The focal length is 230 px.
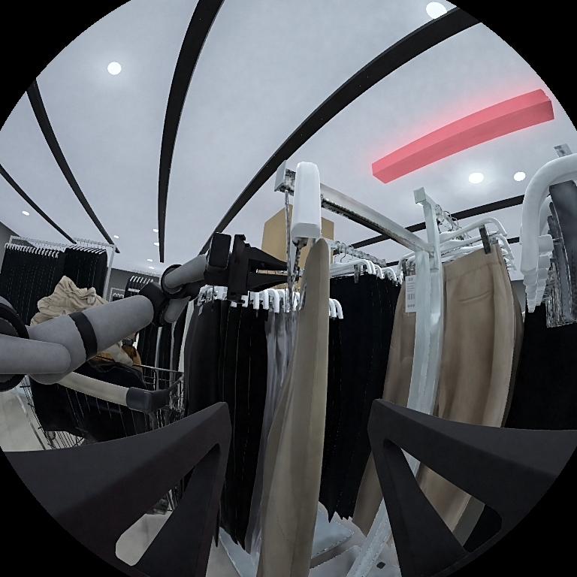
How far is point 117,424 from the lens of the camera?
31.1 centimetres

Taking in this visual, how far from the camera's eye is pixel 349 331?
2.371ft

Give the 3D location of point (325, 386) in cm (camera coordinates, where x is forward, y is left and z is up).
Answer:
(8.3, -1.5, -3.9)

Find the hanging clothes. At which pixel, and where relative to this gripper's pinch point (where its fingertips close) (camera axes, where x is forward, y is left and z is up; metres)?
[474,360], offset (0.267, -0.373, -0.101)

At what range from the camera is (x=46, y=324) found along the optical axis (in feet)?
0.482

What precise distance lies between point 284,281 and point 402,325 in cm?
40.9

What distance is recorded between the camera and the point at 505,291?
0.299m

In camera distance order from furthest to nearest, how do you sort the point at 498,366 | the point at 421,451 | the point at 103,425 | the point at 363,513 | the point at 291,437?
the point at 363,513, the point at 103,425, the point at 498,366, the point at 291,437, the point at 421,451

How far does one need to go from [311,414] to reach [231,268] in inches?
10.91

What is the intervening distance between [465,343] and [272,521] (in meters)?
0.474

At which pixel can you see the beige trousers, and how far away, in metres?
[293, 434], 0.081 metres

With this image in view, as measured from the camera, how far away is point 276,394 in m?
0.478

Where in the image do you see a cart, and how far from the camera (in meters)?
(134, 403), 0.231 meters

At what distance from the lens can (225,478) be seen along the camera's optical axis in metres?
0.418

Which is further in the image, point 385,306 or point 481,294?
point 385,306

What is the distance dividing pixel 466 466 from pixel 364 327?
2.283 ft

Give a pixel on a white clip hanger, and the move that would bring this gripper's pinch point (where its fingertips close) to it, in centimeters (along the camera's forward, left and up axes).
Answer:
(308, 217), offset (0.8, -0.3, 6.9)

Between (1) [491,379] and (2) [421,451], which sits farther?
(1) [491,379]

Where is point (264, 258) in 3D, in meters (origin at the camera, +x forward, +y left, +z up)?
(0.330, 0.035, 0.044)

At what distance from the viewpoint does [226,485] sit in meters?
0.412

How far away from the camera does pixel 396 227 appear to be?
0.363 metres
